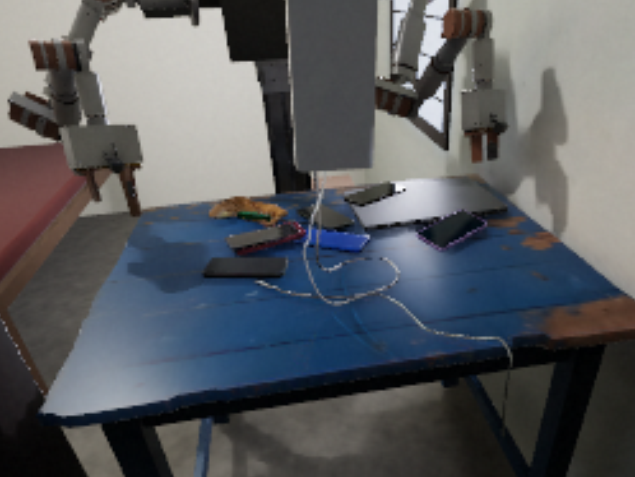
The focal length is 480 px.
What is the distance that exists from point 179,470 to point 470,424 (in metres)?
0.944

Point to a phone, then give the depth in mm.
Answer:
(447, 230), 1073 mm

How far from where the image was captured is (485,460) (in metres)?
1.381

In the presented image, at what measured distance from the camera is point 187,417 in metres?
0.802

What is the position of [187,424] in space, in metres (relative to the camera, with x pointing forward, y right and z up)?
(1.642, -0.440, -0.647)

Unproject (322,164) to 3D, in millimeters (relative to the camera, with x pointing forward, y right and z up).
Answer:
(551, 9, 79)

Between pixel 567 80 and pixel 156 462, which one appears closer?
pixel 156 462

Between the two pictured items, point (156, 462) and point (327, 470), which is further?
point (327, 470)

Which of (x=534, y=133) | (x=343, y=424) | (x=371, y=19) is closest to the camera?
(x=371, y=19)

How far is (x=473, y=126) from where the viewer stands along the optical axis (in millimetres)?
1085

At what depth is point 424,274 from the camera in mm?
949

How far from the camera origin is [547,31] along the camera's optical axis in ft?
3.547

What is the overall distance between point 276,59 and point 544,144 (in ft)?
2.559

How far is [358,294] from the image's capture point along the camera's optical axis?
2.895 ft

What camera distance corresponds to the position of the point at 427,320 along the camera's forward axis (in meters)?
0.811

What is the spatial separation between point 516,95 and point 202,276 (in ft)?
2.922

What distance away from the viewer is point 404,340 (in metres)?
0.767

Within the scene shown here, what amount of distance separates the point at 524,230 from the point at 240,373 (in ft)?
2.384

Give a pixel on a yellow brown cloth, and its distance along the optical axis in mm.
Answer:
[248, 205], 1287 mm
